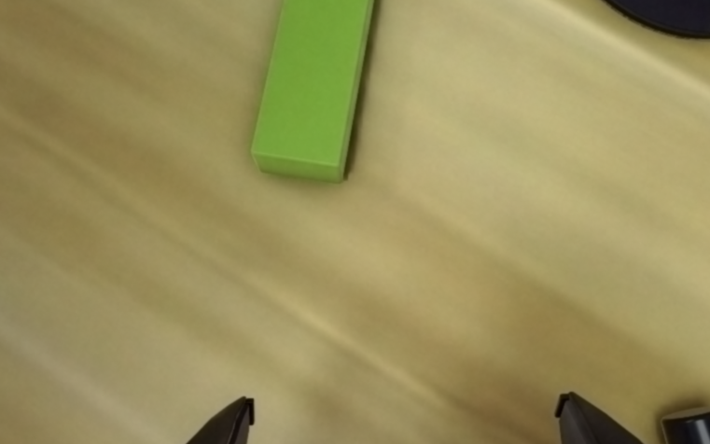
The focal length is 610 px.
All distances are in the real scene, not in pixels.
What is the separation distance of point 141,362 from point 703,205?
0.520ft

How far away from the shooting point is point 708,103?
0.581ft

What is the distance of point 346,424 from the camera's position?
0.154 metres

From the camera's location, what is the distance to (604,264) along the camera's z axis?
164mm

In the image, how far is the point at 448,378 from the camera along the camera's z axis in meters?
0.157

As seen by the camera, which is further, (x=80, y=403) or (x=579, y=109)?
(x=579, y=109)

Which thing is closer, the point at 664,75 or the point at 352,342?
the point at 352,342

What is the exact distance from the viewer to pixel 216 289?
0.538ft

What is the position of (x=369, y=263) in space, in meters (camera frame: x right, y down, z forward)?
(0.004, 0.011, 0.165)

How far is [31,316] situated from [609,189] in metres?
0.160

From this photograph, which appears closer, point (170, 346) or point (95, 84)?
point (170, 346)

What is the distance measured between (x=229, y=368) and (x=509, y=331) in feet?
0.241

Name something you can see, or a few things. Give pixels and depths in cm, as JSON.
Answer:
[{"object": "green block", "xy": [315, 147], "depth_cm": 15.9}]

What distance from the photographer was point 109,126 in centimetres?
17.7

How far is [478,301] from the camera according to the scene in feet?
0.532

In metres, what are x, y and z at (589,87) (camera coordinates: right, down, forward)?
(0.069, -0.040, 0.179)

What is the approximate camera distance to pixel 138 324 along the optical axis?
0.531 feet
